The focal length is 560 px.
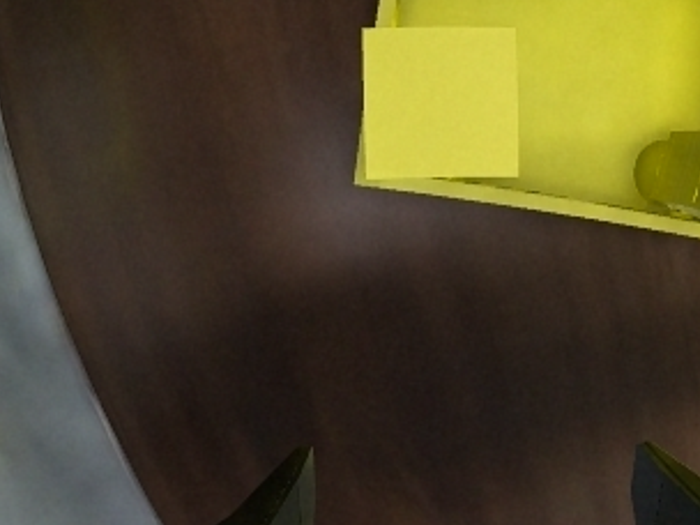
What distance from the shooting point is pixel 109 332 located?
0.277 meters

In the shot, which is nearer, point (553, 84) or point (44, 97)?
point (553, 84)

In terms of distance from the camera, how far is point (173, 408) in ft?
0.921

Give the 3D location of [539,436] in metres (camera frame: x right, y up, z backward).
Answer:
(0.095, -0.088, -0.261)

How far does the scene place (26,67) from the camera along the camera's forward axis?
25.5cm

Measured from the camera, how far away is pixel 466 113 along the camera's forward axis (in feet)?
0.338

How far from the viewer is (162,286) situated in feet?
0.879

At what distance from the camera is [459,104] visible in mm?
103

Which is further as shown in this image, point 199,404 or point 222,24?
point 199,404

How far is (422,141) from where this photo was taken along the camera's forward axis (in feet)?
0.345

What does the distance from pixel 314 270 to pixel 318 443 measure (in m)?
0.090

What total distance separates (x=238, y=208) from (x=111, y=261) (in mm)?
75

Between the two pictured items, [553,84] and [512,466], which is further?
[512,466]

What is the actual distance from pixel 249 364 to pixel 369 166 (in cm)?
18.5

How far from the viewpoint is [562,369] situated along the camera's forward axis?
0.831 ft

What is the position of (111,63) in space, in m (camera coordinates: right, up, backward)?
(-0.120, 0.098, -0.250)

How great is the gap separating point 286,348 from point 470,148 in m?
0.182

